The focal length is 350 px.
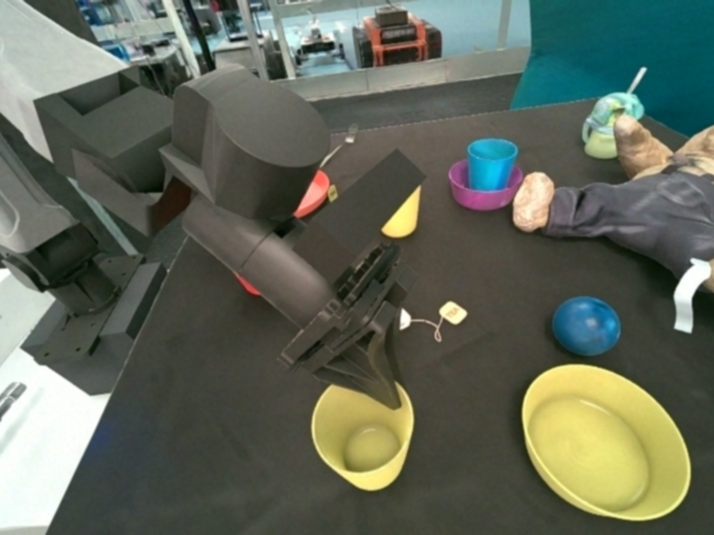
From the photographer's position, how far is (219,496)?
32.2 centimetres

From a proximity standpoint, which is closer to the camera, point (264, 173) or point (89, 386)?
point (264, 173)

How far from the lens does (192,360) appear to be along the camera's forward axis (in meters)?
0.44

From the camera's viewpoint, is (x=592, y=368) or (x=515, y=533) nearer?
(x=515, y=533)

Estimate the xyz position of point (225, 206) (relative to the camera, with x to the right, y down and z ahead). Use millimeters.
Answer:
(-70, -33, 193)

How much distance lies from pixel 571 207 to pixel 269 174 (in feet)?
1.45

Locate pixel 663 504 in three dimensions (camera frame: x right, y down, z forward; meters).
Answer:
(0.221, 0.171, 0.232)

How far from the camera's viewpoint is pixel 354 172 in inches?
28.47

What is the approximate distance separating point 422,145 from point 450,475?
0.66 metres

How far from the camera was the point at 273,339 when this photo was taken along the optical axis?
440mm

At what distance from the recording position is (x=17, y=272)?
44.3 centimetres

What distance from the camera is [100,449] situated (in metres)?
0.37

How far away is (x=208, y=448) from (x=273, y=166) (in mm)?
316

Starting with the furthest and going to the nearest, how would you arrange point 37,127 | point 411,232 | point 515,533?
point 411,232 > point 515,533 > point 37,127

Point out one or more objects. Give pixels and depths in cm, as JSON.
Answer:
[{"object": "blue ball", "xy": [587, 331], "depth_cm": 32.3}, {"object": "purple bowl", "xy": [486, 198], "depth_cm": 53.7}, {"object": "yellow bowl", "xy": [582, 437], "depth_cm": 30.0}, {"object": "blue cup", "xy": [490, 154], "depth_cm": 57.5}]

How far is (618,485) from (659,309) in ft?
0.74

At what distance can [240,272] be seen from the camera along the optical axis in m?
0.23

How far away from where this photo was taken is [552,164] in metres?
0.64
